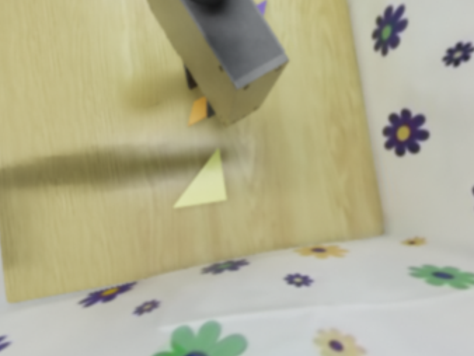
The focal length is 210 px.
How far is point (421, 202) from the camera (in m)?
0.290
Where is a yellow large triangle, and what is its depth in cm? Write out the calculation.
Location: (211, 177)
Endpoints: (196, 178), (225, 200)
Span in pixels = √((225 - 196)² + (200 - 178)²) = 36 px
Actual span ≈ 5.7 cm
Depth = focal length · actual span / span in pixels = 210 · 5.7 / 36 = 33.2 cm
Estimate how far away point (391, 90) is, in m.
0.311
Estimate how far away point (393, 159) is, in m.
0.326
